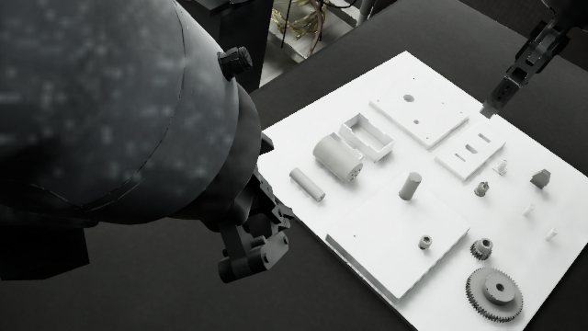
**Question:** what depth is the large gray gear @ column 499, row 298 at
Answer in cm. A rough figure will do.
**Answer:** Close to 56 cm.

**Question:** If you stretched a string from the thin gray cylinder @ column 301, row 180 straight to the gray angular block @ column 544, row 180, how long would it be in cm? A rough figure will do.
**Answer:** Straight line: 33 cm.

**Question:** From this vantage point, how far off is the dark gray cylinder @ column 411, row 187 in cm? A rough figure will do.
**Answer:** Close to 62 cm.

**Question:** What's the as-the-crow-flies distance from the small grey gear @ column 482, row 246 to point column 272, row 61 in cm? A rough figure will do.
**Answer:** Around 158 cm.

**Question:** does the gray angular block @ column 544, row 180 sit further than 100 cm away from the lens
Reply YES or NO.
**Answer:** NO

